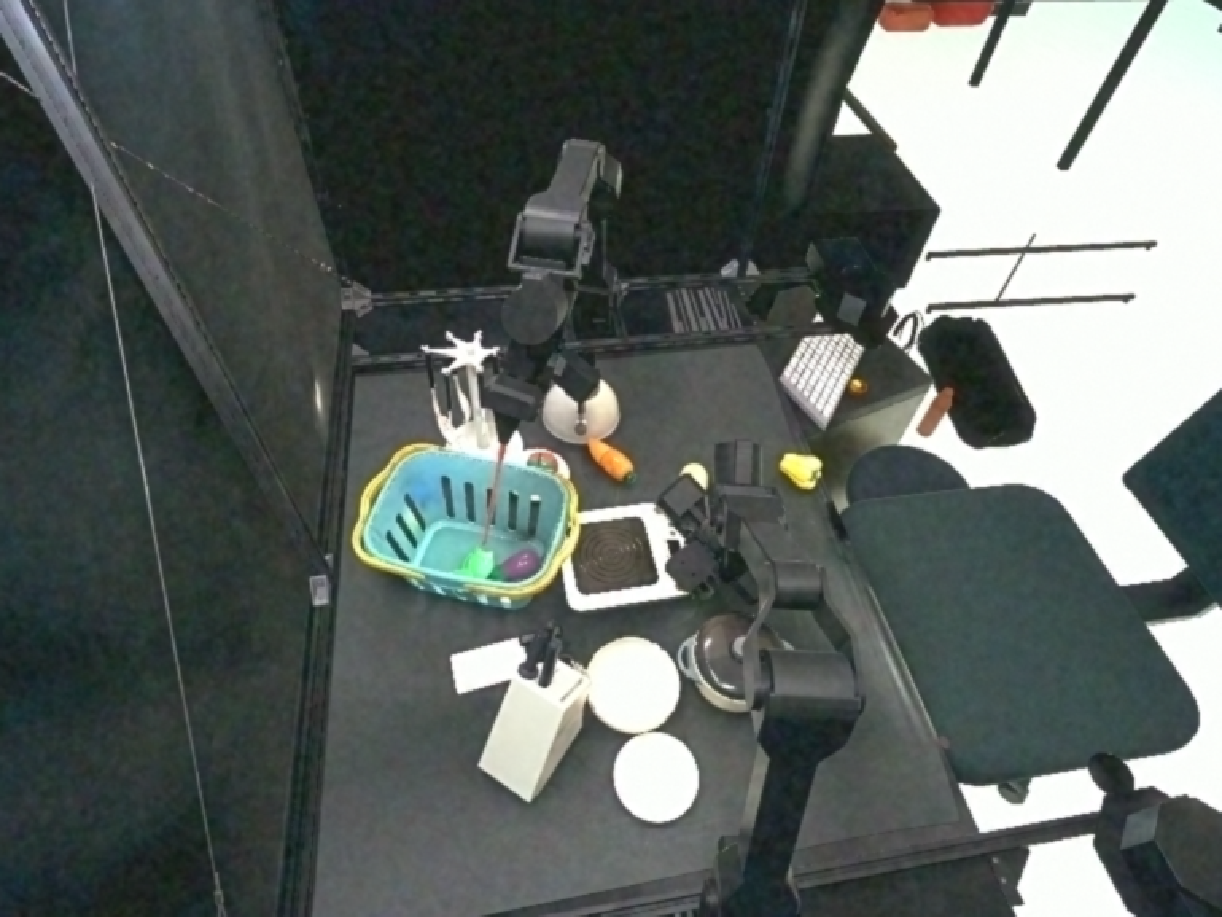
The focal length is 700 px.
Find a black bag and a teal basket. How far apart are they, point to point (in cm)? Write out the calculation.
Black bag: at (985, 386), depth: about 213.2 cm
Teal basket: at (424, 483), depth: about 97.5 cm
Difference across the image: about 141.7 cm
Depth difference = 213.2 - 97.5 = 115.7 cm
Straight-line distance = sqrt(difference across the image^2 + depth difference^2) = sqrt(141.7^2 + 115.7^2) = 182.9 cm
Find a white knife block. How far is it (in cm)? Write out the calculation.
Pixel: (549, 729)
Edge pixels: (497, 779), (569, 666)
Size in pixels = sqrt((569 - 497)^2 + (779 - 666)^2) = 134 px
Physical size: about 14.9 cm
Distance = focal length * physical size / size in pixels = 700 * 14.9 / 134 = 77.8 cm
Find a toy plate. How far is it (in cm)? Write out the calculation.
Pixel: (643, 772)
Edge pixels: (614, 776), (698, 776)
Size in pixels = 698 - 614 = 84 px
Physical size: about 9.8 cm
Distance = focal length * physical size / size in pixels = 700 * 9.8 / 84 = 81.7 cm
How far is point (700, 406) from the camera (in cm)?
120.3
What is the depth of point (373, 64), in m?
1.013
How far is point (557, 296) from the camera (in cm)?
70.5
